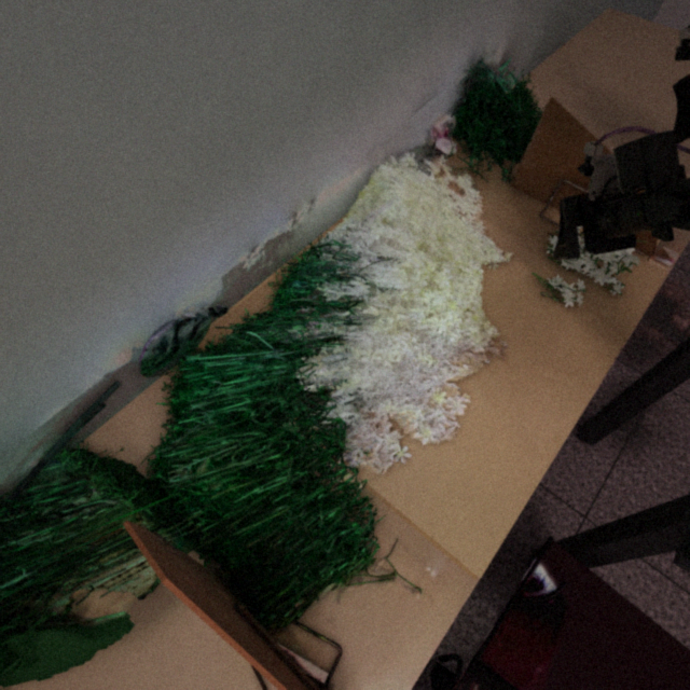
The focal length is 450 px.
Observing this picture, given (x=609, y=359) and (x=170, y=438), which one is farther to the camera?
(x=609, y=359)

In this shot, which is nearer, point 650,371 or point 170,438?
point 170,438

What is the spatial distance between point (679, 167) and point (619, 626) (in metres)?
0.803

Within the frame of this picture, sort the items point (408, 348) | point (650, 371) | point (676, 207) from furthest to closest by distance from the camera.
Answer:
point (650, 371), point (408, 348), point (676, 207)

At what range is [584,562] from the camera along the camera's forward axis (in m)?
1.025

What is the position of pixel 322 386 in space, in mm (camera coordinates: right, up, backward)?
(-35, -66, -713)

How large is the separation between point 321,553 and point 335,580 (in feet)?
0.136

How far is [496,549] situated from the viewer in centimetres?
63.9

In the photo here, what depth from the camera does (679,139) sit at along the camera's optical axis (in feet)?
2.946

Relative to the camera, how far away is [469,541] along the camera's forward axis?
2.113 feet

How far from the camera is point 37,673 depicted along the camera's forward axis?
1.893 ft

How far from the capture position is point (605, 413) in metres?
1.331

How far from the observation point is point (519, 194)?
1034 mm

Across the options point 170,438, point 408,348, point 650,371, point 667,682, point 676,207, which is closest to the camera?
point 676,207

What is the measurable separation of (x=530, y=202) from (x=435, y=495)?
2.335ft

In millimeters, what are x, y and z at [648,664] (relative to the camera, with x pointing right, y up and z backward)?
(546, -575, -806)

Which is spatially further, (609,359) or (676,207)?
(609,359)

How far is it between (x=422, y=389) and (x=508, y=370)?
0.536ft

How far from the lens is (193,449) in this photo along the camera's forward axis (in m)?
0.622

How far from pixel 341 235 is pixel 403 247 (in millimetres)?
114

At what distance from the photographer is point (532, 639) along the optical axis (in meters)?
0.824

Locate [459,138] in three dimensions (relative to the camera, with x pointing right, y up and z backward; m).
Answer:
(0.291, 0.523, -1.134)

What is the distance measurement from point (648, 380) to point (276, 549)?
1.034 meters
